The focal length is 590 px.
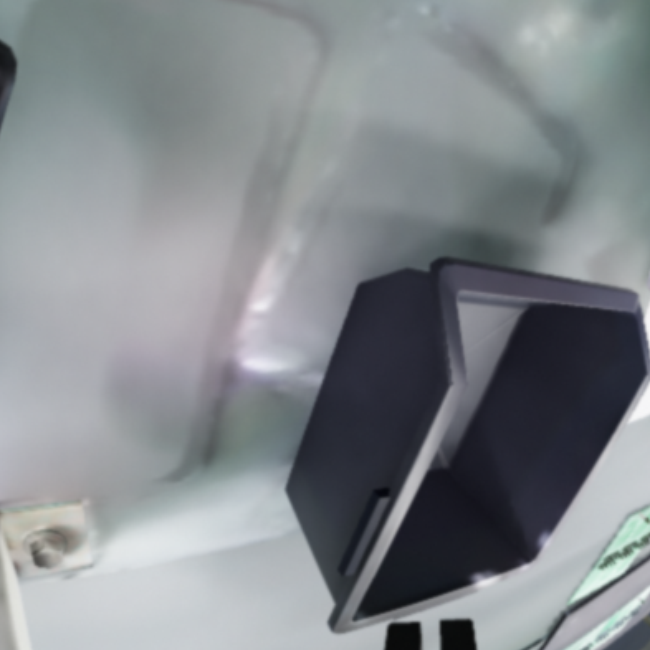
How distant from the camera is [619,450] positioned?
0.463m

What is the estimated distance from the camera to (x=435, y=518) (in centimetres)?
28.1

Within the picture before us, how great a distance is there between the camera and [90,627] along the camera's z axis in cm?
27.2

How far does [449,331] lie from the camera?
6.58 inches

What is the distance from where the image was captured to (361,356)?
21.7 cm

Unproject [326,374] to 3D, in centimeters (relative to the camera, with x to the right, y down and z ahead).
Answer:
(0.1, 2.0, 23.9)

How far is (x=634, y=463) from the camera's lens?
0.502 metres

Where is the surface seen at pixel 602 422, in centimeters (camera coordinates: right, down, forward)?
(12.3, 4.6, 24.4)

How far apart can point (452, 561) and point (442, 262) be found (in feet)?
0.517

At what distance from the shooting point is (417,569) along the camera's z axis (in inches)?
9.76

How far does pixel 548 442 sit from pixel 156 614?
224mm

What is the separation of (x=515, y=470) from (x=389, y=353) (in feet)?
0.417

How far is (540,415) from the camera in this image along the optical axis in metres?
0.271

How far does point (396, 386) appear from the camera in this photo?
0.195 meters

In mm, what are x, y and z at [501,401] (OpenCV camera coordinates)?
(89, 40, 290)
